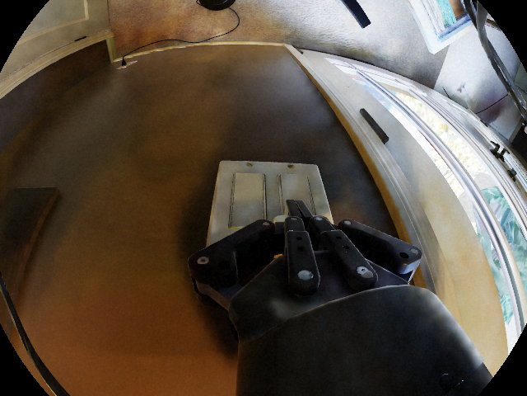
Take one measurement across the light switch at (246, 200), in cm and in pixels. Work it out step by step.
True size ≈ 2.8 cm
Opposite edges: (233, 200), (262, 200)
Size in pixels = 262 - 233 = 29 px
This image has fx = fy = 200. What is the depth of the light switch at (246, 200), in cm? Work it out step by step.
Distance from the camera = focal length × true size / size in pixels = 200 × 2.8 / 29 = 19.3 cm
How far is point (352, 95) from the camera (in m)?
0.45
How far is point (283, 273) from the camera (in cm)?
8.2
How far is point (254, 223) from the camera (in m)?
0.12
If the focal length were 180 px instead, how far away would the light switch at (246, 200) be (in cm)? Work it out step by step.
Distance from the camera = focal length × true size / size in pixels = 180 × 2.8 / 29 = 17.4 cm
